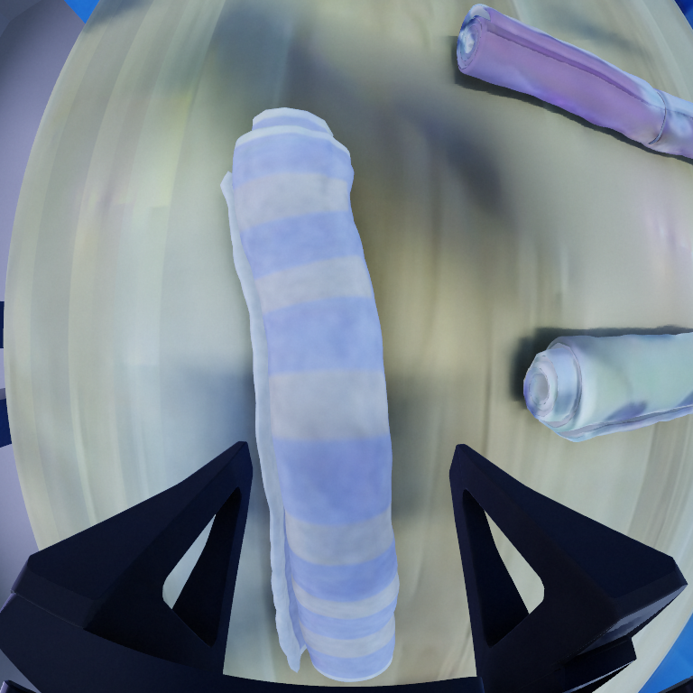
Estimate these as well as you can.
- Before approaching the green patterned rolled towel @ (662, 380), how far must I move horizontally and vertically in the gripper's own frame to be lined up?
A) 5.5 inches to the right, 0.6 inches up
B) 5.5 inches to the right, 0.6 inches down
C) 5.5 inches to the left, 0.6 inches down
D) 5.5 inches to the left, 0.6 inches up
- A)
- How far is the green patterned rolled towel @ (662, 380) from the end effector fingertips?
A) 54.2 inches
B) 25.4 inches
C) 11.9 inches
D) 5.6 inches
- D)
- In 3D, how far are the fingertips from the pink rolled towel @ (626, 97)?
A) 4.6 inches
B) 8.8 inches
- B)
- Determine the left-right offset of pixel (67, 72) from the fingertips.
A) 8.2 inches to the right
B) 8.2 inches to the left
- B)
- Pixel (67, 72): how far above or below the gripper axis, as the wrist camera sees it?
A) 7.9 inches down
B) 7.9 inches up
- B)
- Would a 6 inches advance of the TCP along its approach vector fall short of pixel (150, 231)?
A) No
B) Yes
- A)
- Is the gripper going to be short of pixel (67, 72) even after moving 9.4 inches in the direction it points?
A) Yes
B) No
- B)
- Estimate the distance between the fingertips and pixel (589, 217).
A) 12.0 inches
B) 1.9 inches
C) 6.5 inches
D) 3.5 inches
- C)
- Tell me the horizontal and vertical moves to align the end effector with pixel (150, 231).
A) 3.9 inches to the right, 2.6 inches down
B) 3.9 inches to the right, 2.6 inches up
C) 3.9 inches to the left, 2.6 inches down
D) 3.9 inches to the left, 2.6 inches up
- D)
